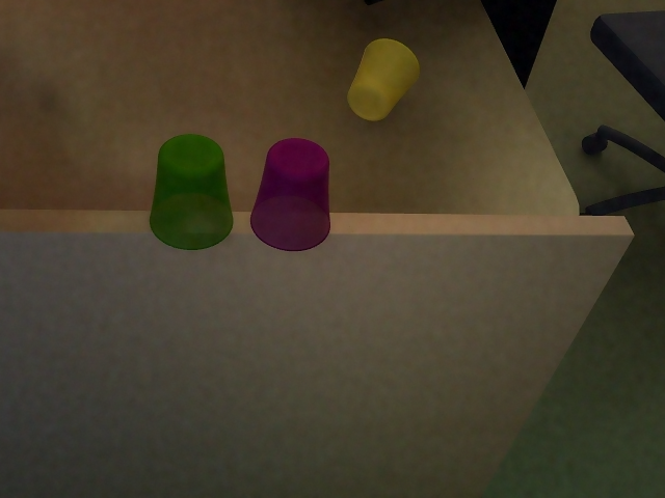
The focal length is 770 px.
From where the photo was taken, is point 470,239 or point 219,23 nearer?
point 470,239

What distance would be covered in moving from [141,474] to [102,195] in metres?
0.428

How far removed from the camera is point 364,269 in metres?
0.777

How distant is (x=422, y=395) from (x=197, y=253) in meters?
0.389

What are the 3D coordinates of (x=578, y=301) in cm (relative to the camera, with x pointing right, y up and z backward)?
(27.8, -5.9, -86.2)

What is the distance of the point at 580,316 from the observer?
88.5cm

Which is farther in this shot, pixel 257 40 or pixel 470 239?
pixel 257 40

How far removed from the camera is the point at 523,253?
78.8cm

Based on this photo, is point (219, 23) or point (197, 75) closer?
point (197, 75)

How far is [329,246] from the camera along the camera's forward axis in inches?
29.36

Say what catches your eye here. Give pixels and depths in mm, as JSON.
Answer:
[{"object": "purple plastic cup", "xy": [296, 183], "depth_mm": 661}, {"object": "green plastic cup", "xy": [198, 208], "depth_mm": 668}, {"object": "yellow plastic cup", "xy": [380, 64], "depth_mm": 931}]

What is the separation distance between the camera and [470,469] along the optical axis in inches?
45.31

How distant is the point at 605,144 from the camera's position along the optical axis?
2201 mm

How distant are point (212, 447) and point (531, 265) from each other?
487 millimetres

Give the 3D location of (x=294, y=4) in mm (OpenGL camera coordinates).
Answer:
(-56, 359, -1126)

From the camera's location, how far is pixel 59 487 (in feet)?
3.414

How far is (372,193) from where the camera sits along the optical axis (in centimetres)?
86.7

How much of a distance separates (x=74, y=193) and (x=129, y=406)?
267 mm
